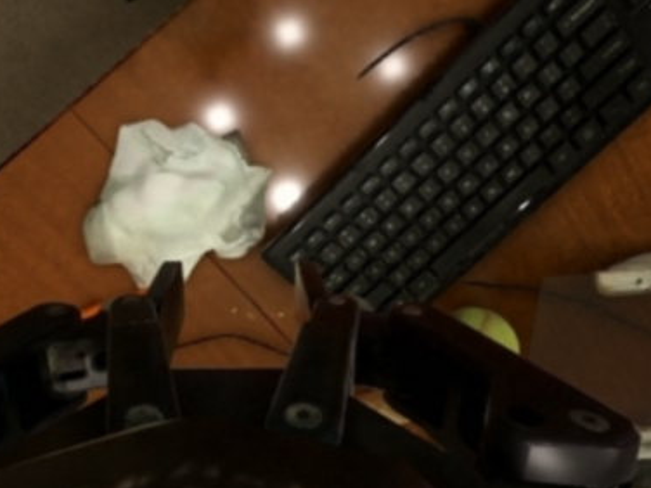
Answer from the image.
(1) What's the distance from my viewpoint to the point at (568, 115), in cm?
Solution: ~39.2 cm
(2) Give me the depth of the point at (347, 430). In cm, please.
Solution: ~8.7 cm
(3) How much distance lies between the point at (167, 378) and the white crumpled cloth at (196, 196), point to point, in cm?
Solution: ~29.7 cm
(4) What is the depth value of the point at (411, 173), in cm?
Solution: ~38.3 cm
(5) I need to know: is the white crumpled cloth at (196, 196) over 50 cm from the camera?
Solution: no
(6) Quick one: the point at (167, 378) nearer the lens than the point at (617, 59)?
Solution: yes
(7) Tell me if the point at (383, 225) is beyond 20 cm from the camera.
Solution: yes
